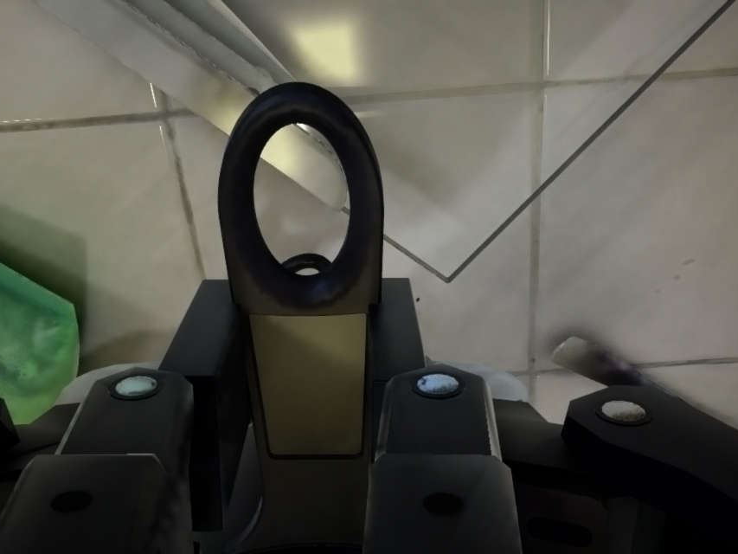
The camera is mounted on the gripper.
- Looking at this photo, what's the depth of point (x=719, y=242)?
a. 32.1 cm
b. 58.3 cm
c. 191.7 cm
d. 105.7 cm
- a
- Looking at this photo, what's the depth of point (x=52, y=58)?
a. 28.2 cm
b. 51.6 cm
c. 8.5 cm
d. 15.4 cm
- a
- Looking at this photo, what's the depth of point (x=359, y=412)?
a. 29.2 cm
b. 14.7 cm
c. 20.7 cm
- b
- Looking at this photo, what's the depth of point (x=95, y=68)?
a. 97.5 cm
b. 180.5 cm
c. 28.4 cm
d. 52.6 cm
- c
